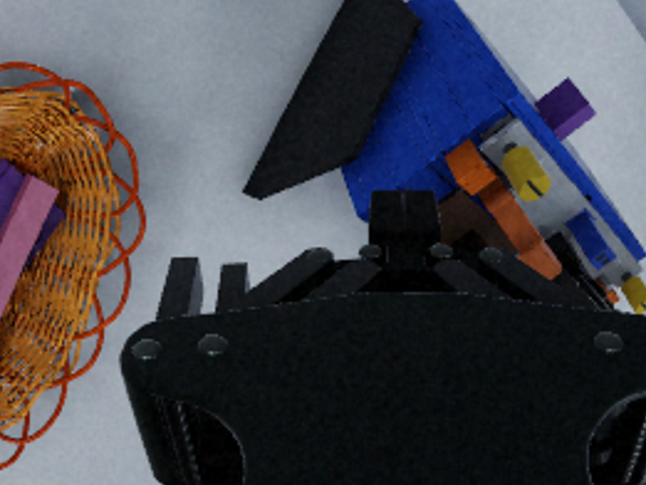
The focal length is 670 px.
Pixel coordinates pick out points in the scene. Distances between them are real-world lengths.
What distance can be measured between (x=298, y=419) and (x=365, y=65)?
277mm

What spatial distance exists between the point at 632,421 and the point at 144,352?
74 mm

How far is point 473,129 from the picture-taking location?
27.9 centimetres

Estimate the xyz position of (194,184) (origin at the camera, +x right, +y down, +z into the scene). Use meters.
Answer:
(-0.067, -0.029, 0.346)

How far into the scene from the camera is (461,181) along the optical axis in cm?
27.8

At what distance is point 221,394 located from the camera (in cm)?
9.1

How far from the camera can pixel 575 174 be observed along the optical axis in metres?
0.317

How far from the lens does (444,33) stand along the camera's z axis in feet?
1.034

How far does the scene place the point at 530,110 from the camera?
27.7 centimetres

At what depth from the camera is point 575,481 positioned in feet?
0.241

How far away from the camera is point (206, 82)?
0.337 m

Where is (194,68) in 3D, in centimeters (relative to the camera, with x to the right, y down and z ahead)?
(-6.7, -8.8, 33.0)

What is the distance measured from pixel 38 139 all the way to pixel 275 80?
5.50 inches
